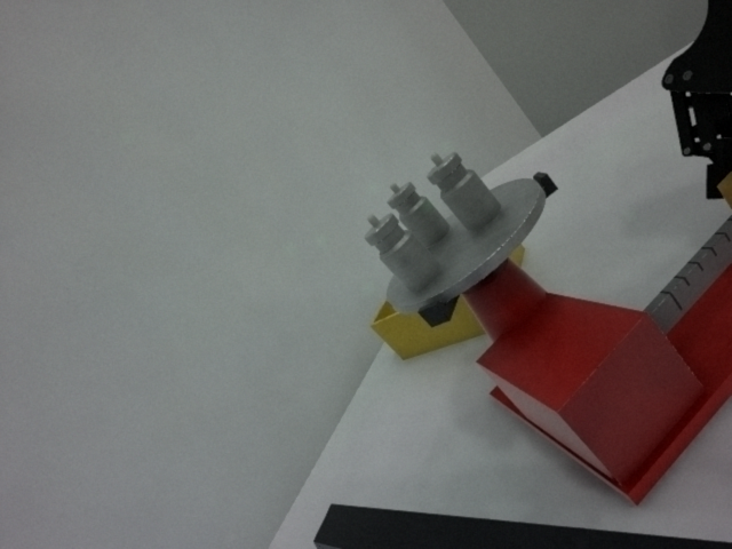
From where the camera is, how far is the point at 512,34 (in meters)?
1.003

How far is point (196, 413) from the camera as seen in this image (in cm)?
34.1

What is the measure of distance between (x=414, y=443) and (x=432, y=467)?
0.112 feet

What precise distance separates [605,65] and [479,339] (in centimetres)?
97.7

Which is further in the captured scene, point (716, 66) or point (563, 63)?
point (563, 63)

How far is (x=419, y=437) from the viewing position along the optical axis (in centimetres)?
29.9

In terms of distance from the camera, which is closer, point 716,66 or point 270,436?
point 716,66

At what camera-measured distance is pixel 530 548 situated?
0.240 feet

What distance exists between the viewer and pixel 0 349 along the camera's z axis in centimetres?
27.9

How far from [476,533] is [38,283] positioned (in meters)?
0.363

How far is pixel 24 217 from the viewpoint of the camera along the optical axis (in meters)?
0.314

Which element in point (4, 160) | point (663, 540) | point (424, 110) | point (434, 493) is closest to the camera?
point (663, 540)

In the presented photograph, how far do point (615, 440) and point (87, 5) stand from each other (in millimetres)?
593

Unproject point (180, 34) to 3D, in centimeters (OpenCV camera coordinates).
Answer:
(-22.7, -29.3, 47.1)

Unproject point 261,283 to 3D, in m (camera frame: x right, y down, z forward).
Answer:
(-0.115, 0.009, 0.422)

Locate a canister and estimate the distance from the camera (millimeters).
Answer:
(418, 215), 234 millimeters

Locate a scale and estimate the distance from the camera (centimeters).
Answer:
(638,382), 16.2 centimeters

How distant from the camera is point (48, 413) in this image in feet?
0.928

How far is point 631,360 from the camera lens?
16.0 centimetres
